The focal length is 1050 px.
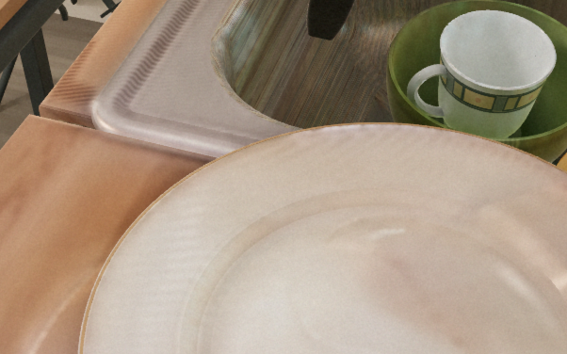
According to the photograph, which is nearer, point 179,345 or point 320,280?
point 179,345

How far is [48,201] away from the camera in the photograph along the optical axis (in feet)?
1.78

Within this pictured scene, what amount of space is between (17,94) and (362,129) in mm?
1570

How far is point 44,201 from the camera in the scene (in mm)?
542

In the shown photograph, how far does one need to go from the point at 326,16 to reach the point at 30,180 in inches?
7.08

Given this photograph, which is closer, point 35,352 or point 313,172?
point 35,352

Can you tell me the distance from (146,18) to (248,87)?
88 millimetres

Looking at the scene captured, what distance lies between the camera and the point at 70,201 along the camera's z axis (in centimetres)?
54.2

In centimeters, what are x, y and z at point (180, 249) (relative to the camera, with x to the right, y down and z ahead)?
(-4.8, 3.4, 49.5)

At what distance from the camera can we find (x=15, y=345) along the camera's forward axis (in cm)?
47.7

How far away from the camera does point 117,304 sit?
0.47 m

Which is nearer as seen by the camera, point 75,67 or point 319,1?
point 319,1

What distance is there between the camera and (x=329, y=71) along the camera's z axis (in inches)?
34.71

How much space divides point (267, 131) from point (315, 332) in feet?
0.47

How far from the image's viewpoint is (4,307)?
493 millimetres

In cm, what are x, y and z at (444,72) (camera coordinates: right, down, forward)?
(11.9, -7.8, 78.3)

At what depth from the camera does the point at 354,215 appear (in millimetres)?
521

